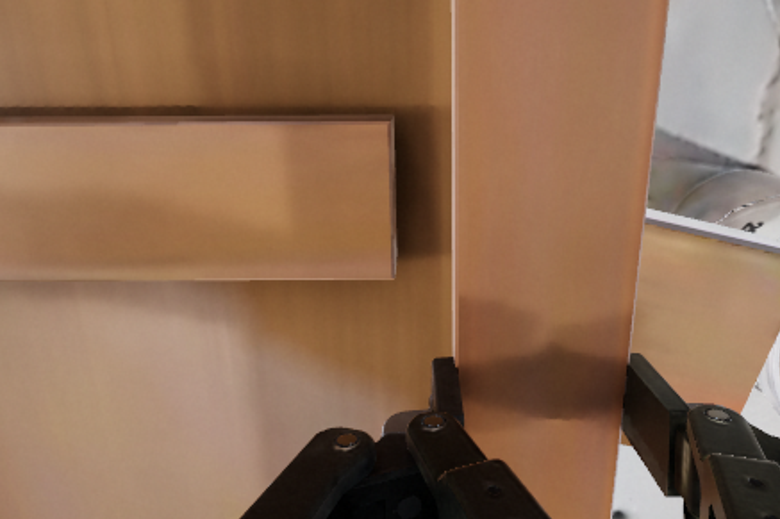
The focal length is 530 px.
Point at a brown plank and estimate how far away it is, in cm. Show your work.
Position in the image: (124, 170)
Edges: (69, 116), (70, 281)
Size in pixels = sqrt((70 - 69)^2 + (281 - 116)^2) = 165 px
Actual size: about 5.4 cm
Depth = focal length * actual size / size in pixels = 530 * 5.4 / 165 = 17.3 cm
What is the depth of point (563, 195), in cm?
13.3
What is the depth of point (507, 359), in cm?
14.8
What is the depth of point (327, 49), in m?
0.17
